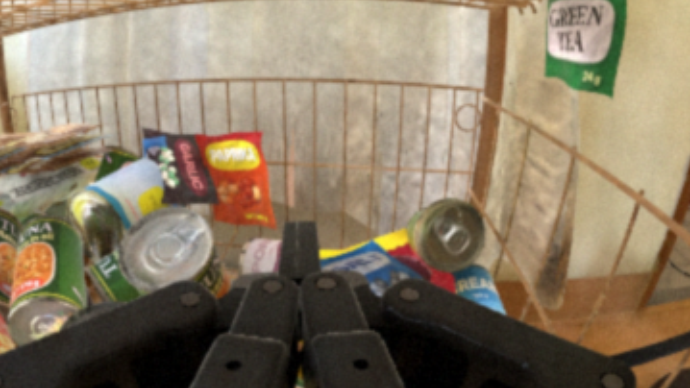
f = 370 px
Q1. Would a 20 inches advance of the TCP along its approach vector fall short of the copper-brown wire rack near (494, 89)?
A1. No.

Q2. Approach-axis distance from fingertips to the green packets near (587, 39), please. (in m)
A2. 0.048 metres ahead.

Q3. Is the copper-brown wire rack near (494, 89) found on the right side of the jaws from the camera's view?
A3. Yes.

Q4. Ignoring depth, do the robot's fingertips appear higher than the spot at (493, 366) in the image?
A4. Yes.

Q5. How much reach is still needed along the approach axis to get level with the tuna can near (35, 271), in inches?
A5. 1.3 inches more.

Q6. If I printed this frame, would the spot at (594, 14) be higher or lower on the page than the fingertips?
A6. In the frame, the spot at (594, 14) appears higher than the fingertips.

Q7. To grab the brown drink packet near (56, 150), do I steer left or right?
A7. Left for the brown drink packet near (56, 150).

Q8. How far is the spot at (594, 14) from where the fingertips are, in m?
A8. 0.195 metres from the fingertips.

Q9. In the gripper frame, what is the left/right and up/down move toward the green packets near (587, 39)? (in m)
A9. You'd move 0.154 metres to the right and 0.089 metres up.

